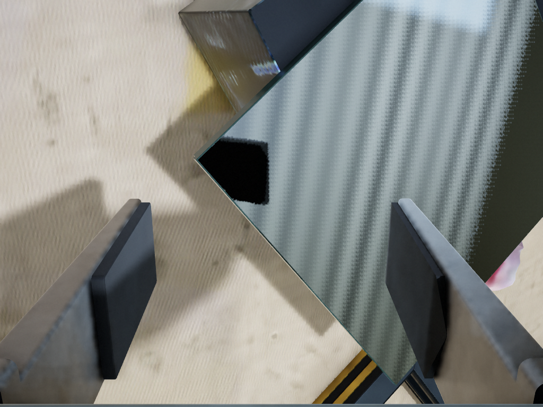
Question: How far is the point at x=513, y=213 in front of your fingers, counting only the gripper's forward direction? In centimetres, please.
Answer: 9.6

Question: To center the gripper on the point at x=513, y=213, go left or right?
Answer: right

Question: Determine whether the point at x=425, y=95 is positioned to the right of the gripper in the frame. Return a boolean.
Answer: true

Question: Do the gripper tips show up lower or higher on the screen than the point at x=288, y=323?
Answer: higher

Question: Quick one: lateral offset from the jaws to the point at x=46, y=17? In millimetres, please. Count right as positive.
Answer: -91

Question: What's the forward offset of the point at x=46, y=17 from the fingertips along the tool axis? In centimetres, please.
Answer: 7.4

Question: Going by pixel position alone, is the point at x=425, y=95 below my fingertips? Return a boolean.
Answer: false

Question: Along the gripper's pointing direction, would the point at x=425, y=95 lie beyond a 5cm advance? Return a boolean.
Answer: true

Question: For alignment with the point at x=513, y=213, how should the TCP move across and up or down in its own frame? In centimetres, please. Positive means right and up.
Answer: [12.2, -2.6]

